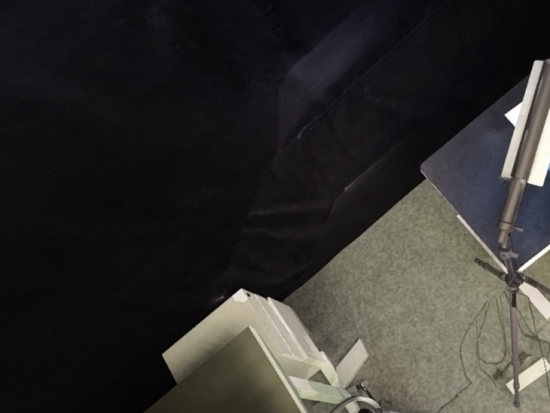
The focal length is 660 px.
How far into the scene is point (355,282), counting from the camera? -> Approximately 3.59 m
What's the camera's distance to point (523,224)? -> Approximately 2.46 m
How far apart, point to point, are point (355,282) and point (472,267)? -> Approximately 0.64 m
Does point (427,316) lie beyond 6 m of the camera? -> No
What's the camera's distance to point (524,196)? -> Approximately 2.50 m
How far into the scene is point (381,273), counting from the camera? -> Approximately 3.55 m
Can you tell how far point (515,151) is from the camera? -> Approximately 1.99 m
